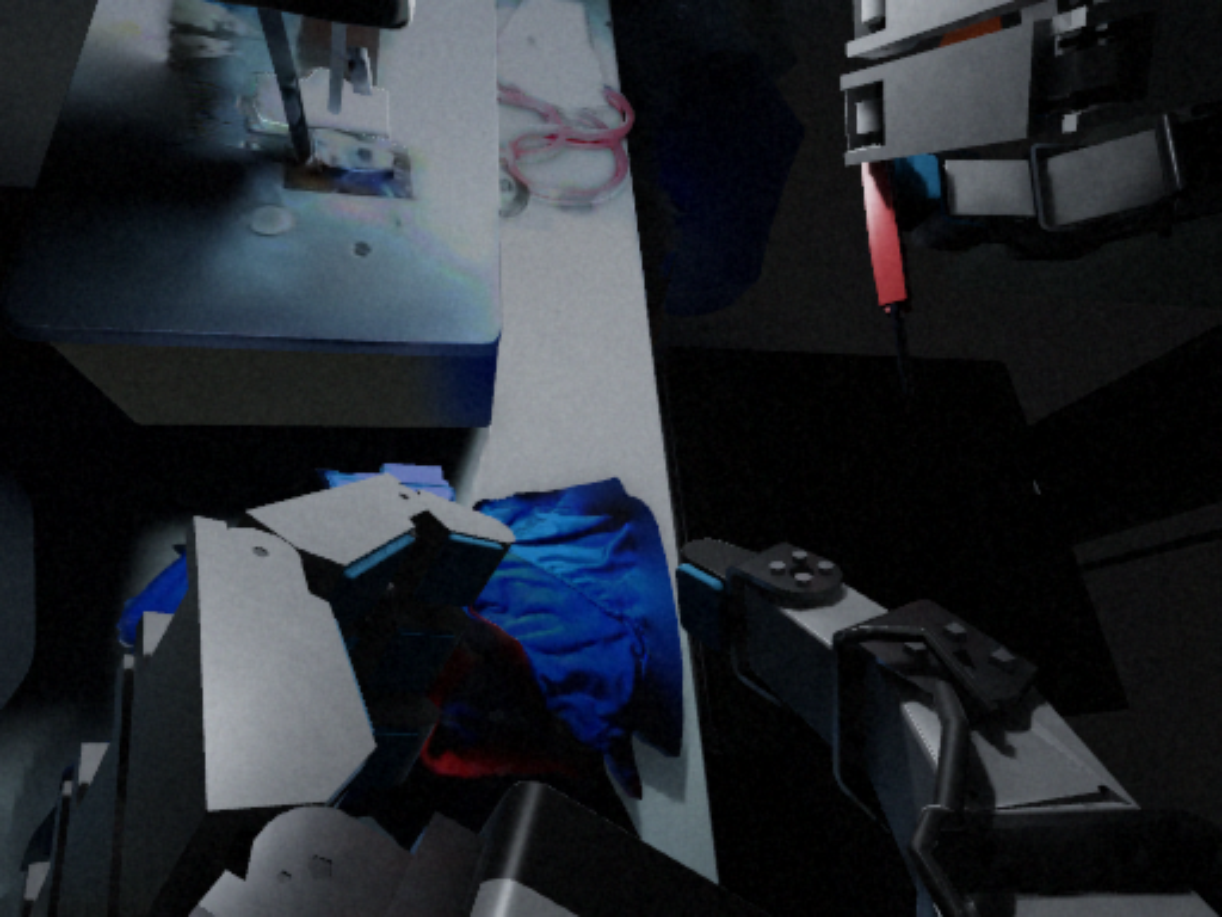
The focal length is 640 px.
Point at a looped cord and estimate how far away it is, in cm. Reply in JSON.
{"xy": [621, 99], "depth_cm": 48.6}
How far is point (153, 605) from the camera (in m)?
0.255
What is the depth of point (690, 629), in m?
0.183
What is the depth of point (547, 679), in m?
0.295
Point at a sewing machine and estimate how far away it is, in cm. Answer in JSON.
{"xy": [242, 392], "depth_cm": 30.4}
